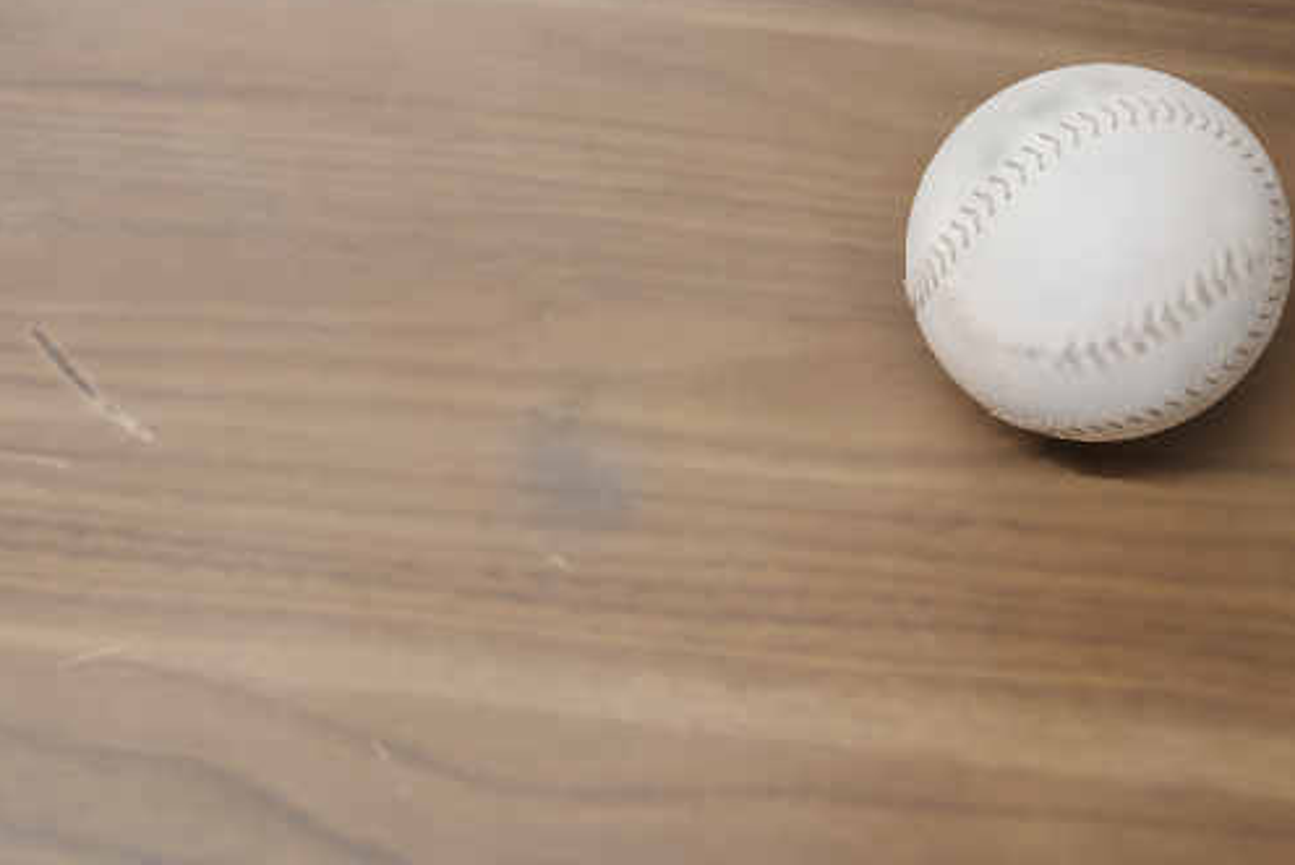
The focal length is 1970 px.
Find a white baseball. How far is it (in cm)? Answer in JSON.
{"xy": [1074, 207], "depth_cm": 35.6}
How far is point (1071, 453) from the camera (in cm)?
41.0
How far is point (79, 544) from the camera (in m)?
0.395
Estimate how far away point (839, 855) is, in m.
0.367
